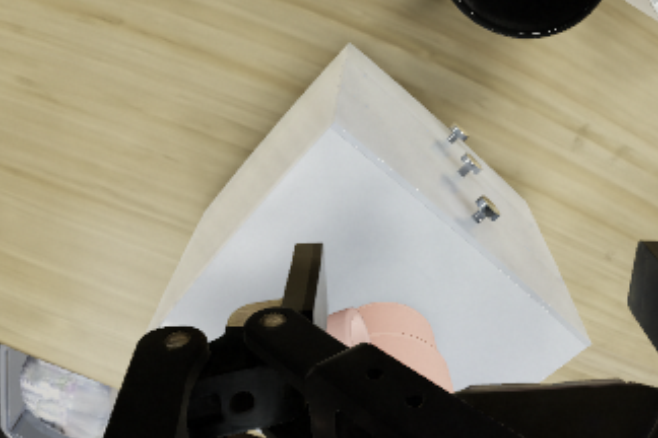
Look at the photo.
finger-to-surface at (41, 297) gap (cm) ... 43.6
